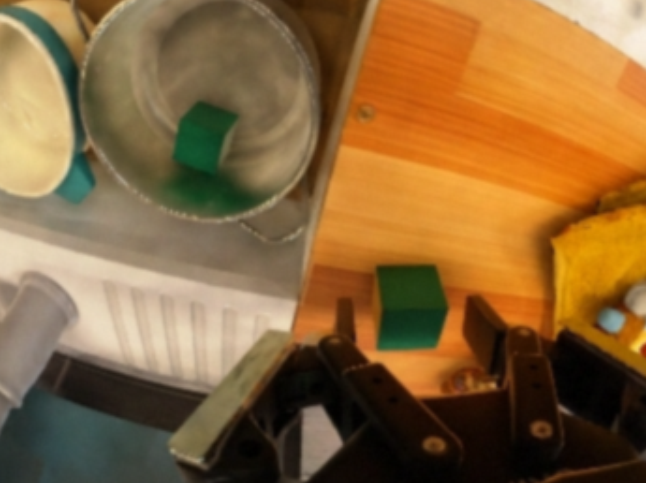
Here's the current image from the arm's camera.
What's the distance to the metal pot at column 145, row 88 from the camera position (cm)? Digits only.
19.8
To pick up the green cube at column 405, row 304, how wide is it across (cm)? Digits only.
3.5
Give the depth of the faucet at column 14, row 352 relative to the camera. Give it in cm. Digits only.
13.0
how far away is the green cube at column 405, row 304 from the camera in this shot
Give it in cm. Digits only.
15.5
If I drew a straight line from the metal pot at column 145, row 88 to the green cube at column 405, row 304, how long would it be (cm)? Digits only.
20.3
